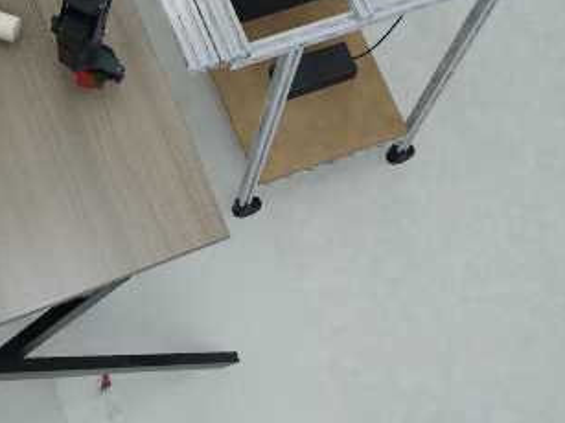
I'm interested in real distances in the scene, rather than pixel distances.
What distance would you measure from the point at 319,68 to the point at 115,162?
0.72 meters

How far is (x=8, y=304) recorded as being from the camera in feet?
4.44

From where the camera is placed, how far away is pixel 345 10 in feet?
7.06

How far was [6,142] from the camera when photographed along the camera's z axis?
55.62 inches

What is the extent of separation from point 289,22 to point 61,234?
2.832 ft

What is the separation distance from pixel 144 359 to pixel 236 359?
0.31m

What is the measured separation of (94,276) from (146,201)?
10.6 cm

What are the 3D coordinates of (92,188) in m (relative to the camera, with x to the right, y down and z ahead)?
(-0.217, -0.026, 1.409)

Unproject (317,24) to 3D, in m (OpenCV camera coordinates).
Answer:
(0.044, -0.234, 1.544)

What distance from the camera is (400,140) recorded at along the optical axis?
2.12m

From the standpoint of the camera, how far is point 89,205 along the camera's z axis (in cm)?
140.2

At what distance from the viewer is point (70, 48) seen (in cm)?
129.9

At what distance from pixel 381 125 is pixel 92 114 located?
29.92 inches

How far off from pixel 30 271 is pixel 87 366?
0.33 m

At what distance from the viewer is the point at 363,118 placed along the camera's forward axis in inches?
82.28

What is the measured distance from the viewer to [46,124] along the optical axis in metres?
1.43

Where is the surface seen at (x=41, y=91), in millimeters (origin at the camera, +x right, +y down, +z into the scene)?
(-283, -141, 1439)

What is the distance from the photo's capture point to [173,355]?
6.239 ft
